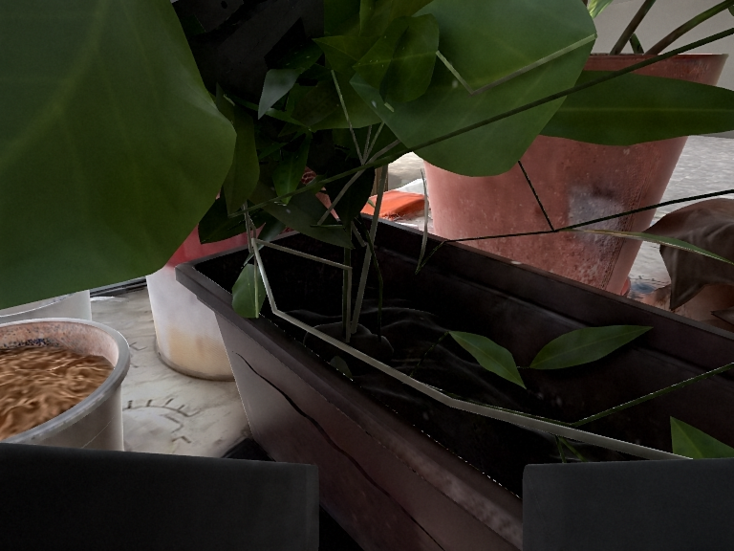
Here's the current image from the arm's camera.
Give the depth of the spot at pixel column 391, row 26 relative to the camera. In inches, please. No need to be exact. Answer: 8 in
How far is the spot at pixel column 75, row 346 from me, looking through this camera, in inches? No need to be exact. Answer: 12 in
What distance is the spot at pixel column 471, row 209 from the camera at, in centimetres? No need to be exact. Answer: 45 cm
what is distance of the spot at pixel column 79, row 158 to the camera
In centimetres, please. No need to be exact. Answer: 11 cm
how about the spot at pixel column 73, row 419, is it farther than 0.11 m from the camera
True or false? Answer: true
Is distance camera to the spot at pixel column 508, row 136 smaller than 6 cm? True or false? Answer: false
